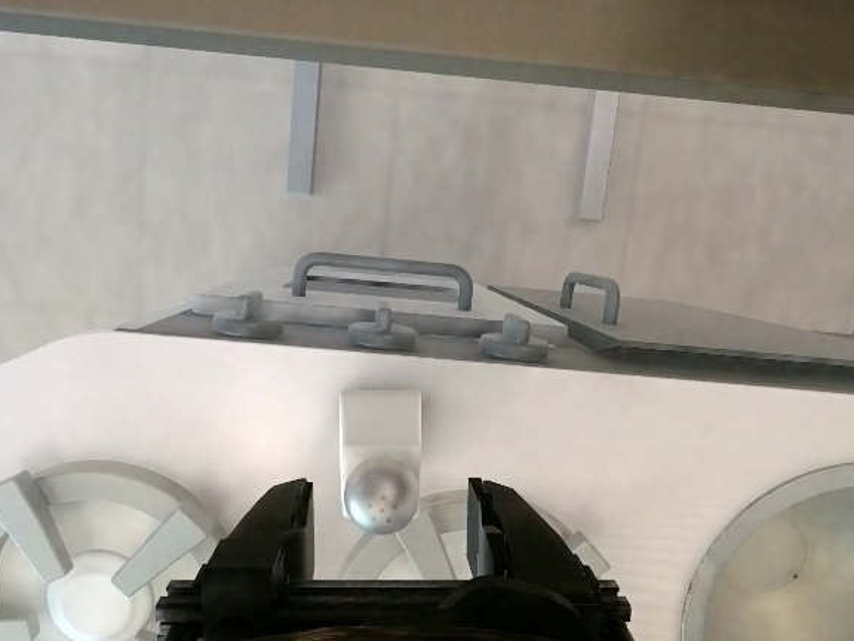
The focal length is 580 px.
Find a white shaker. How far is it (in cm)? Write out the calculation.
Location: (378, 459)
Opposite edges: (339, 462), (421, 462)
Size in the image = 421 - 339 = 82 px
Real size ≈ 2.9 cm
Distance from the camera = focal length * real size / size in the image = 580 * 2.9 / 82 = 20.5 cm
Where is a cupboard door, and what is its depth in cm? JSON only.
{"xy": [599, 324], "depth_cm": 38.5}
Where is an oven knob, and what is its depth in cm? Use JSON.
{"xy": [387, 330], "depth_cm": 29.6}
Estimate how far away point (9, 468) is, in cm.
26.2
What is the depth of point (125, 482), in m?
0.253
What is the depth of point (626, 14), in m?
0.155
